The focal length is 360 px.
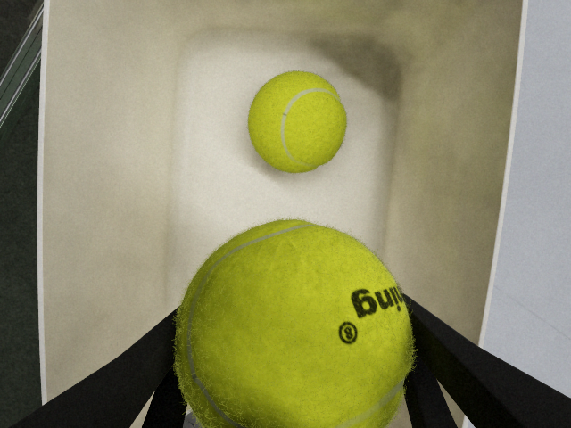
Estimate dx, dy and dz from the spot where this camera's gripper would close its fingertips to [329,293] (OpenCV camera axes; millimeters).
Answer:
(7, -14, -35)

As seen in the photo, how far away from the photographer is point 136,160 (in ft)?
0.710

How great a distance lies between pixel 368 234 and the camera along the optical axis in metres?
0.283

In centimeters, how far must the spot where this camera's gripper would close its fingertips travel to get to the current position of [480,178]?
10.3

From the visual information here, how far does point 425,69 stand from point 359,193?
0.099 meters

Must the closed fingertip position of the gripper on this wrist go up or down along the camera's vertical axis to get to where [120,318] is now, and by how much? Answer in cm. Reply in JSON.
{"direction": "down", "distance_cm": 3.1}

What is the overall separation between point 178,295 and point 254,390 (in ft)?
0.762

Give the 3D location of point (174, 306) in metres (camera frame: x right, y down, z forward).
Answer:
(-0.090, 0.074, 0.288)

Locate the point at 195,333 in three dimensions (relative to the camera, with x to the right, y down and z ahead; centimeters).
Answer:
(-2.1, 2.8, 8.3)

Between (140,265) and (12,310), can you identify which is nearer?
(140,265)

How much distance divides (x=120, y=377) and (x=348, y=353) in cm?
4.6

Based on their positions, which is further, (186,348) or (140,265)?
(140,265)

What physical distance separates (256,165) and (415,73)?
0.128m

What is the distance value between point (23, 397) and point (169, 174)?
1.082 meters

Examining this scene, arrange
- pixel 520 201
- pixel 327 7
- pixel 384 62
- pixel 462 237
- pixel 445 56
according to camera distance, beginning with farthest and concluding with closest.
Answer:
pixel 520 201 > pixel 384 62 > pixel 327 7 > pixel 445 56 > pixel 462 237

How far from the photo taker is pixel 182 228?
284mm

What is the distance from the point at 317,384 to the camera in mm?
72

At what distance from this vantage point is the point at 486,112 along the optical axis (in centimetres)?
15.3

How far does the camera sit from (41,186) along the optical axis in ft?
0.464

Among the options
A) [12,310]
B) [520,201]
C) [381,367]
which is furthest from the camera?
[12,310]

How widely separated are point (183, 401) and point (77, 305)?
0.099 metres

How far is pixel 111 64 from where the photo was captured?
0.180 m

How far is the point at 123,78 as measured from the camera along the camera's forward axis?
19.3 centimetres

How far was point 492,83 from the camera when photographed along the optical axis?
0.492 ft

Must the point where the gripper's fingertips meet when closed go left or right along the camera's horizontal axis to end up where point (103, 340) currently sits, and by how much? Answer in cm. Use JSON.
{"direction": "left", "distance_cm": 10.1}

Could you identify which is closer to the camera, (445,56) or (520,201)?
(445,56)

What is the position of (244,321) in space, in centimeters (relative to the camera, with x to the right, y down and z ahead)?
(-0.9, 2.3, 7.6)
